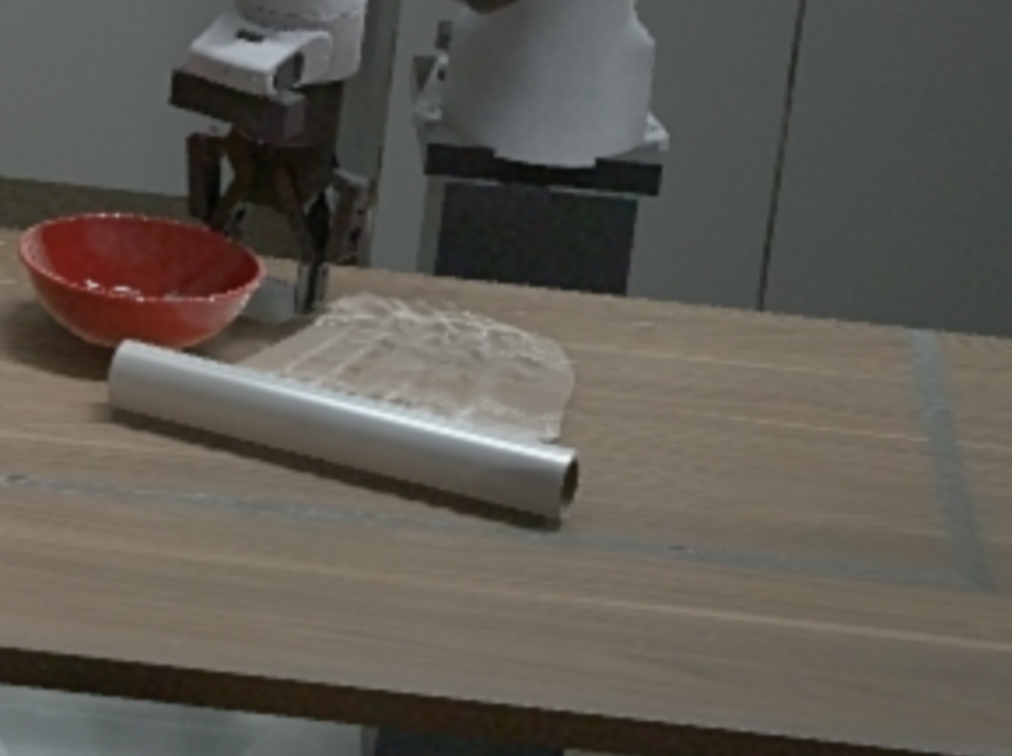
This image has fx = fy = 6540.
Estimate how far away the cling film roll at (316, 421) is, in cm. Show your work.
Actual size ≈ 31.7 cm
Edges: (109, 370), (577, 487)
Size in pixels = √((577 − 109)² + (487 − 370)²) = 482 px
Distance = focal length × actual size / size in pixels = 6540 × 31.7 / 482 = 430.1 cm
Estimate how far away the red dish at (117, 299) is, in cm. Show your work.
Actual size ≈ 15.4 cm
Edges: (28, 281), (261, 281)
Size in pixels = 261 − 28 = 233 px
Distance = focal length × actual size / size in pixels = 6540 × 15.4 / 233 = 432.3 cm
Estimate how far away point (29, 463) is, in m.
4.137
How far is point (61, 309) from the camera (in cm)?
431.5
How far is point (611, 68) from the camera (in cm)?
472.9
